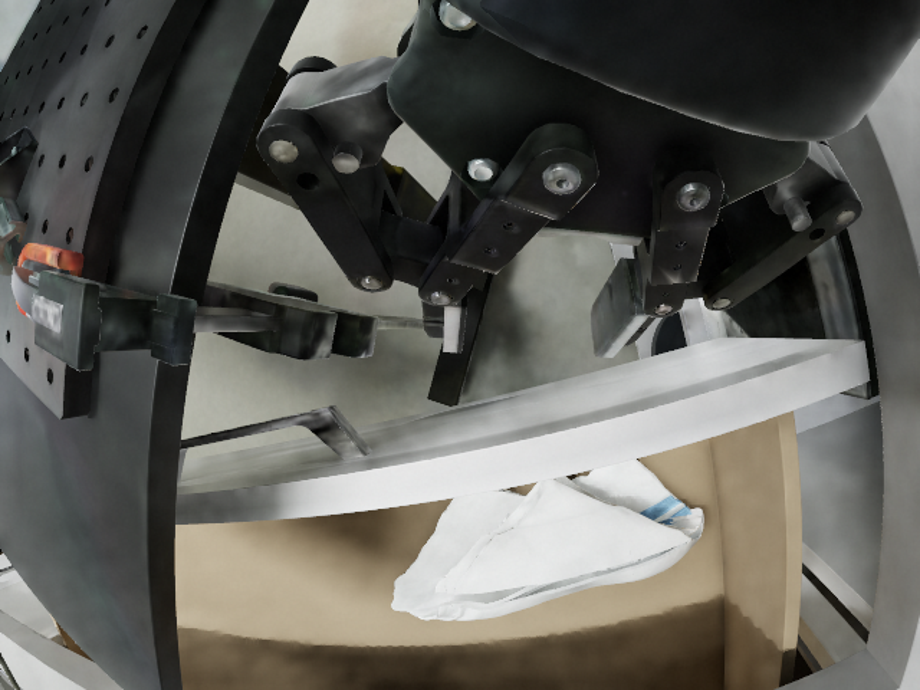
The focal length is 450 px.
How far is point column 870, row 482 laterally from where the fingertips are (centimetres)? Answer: Right by 35.7cm.
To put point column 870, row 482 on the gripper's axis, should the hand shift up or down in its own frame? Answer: Down.
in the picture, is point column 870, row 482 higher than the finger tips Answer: No.
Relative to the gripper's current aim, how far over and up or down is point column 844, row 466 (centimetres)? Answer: Right by 37.5cm, down by 5.2cm.
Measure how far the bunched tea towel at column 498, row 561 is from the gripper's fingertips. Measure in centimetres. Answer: 18.0cm.
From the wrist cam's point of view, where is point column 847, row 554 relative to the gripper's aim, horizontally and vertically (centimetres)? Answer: Right by 25.5cm, down by 12.3cm.
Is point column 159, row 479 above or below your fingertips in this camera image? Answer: Below.
